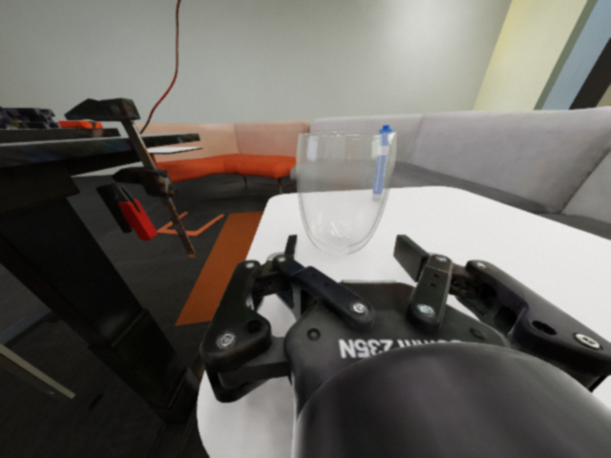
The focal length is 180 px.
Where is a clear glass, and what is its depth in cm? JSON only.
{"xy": [346, 177], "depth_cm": 13.2}
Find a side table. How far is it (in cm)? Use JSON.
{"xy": [152, 153], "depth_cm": 118.9}
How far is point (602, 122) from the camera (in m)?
0.662
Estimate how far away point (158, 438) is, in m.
0.444
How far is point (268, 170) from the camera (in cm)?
163.7
